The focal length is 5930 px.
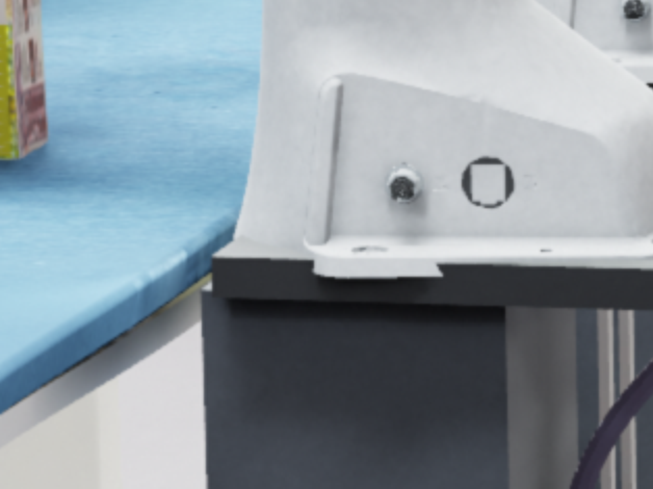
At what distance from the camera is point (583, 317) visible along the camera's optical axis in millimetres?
3139

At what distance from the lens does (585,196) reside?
2625 millimetres

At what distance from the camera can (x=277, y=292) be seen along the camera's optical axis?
8.642 ft

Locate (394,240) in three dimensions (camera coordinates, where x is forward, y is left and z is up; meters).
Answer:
(2.636, -0.030, 0.002)

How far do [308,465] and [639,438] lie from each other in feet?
1.681

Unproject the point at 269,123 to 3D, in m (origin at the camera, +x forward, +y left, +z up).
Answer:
(2.669, 0.026, 0.054)

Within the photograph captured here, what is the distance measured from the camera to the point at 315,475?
2.663m

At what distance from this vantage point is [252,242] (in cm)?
266.8

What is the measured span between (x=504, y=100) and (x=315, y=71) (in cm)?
8.6

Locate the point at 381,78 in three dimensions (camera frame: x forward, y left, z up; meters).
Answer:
(2.623, -0.024, 0.074)

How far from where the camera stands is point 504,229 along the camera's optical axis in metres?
2.631

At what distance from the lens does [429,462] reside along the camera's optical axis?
2648 millimetres

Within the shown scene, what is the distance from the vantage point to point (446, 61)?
8.614 feet

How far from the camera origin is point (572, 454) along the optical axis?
2766 mm
